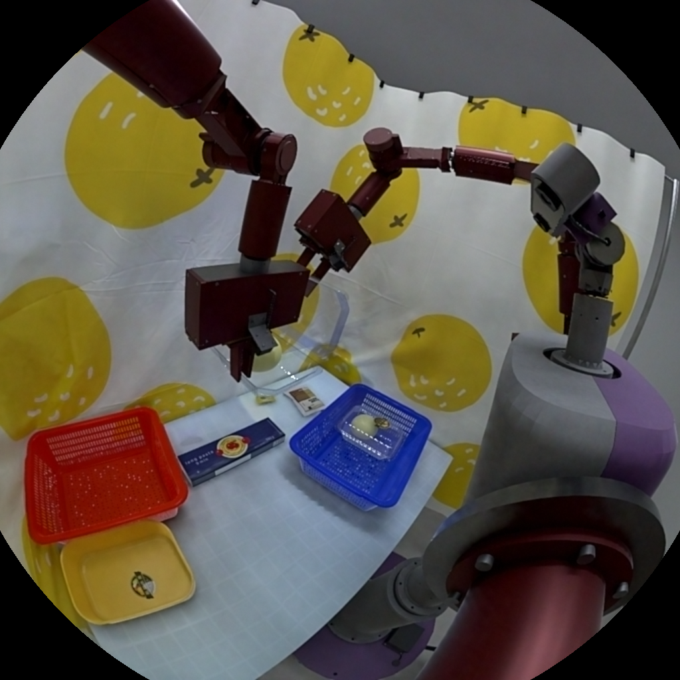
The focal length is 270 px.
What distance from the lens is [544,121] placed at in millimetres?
376

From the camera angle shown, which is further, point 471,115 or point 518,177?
point 471,115

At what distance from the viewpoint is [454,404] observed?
2.388 ft

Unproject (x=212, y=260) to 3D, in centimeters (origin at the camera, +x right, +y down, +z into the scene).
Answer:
(-26.9, -16.8, 50.8)

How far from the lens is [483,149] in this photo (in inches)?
12.86

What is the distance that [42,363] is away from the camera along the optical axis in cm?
27.1

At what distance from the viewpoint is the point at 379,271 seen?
769 millimetres

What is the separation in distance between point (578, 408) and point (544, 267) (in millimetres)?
593

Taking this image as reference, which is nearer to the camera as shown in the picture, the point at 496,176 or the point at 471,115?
the point at 496,176

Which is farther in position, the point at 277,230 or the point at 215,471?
the point at 215,471

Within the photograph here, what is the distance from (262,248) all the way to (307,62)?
0.560m

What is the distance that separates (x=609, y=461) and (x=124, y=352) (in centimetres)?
69.5

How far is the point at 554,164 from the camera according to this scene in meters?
0.116

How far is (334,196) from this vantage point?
0.390 metres

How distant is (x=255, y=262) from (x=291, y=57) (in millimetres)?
555

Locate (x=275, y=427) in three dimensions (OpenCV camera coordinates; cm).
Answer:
(-16.7, 23.0, 66.2)

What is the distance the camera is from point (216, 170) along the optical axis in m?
0.416
